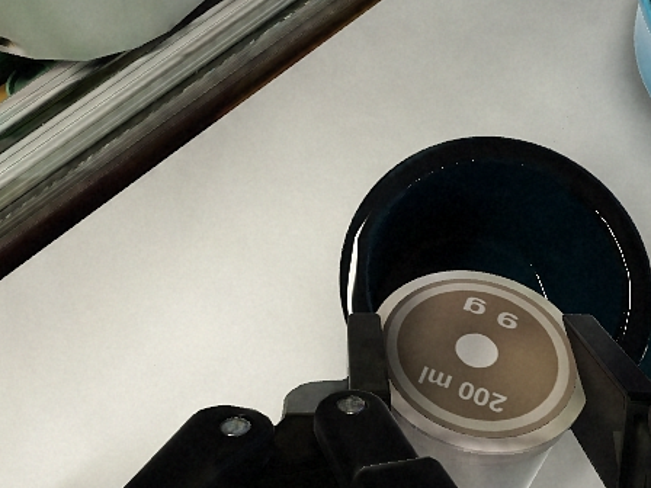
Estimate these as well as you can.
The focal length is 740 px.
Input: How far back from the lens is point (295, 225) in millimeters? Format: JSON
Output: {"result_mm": 352}
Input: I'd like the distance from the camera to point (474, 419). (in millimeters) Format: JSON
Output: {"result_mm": 147}
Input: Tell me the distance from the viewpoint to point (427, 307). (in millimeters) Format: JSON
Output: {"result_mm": 166}
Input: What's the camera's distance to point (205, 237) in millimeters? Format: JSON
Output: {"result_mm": 352}
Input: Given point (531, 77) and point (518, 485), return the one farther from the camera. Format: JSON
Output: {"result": "point (531, 77)"}
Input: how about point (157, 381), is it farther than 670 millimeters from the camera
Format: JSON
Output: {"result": false}
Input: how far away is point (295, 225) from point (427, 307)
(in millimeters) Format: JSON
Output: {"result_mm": 191}
